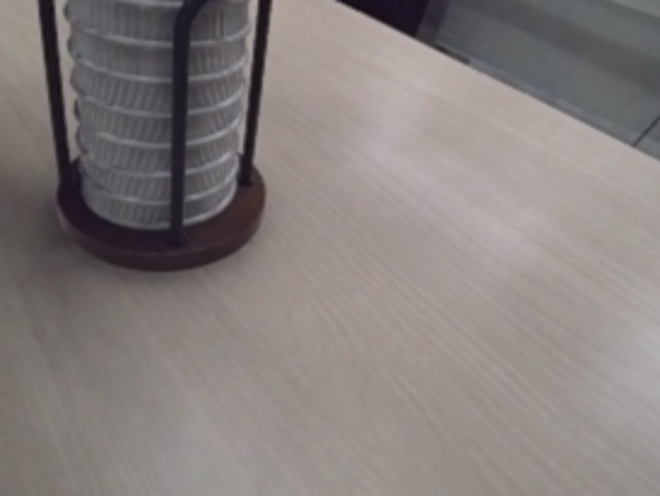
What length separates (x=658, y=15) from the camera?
51.29 inches

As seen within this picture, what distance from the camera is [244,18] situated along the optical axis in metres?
0.206

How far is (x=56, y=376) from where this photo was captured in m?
0.195

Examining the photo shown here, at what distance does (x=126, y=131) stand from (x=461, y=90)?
0.348 meters

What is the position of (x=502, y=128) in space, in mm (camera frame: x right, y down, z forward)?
(138, -100, 424)

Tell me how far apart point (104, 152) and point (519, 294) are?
8.42 inches

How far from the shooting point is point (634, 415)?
0.240 metres

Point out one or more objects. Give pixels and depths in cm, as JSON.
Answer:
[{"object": "black wire cup holder", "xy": [215, 239], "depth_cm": 24.5}]

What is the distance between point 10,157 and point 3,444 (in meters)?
0.172

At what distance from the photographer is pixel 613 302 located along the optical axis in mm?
291

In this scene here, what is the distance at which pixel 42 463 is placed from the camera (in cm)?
17.3

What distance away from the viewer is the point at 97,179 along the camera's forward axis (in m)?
0.228

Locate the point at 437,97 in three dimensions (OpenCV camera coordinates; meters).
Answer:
(0.092, -0.134, 0.448)

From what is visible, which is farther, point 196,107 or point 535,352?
point 535,352

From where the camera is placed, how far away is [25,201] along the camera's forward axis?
0.840 ft

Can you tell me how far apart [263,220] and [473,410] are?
0.444 ft

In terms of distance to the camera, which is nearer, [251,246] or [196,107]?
[196,107]
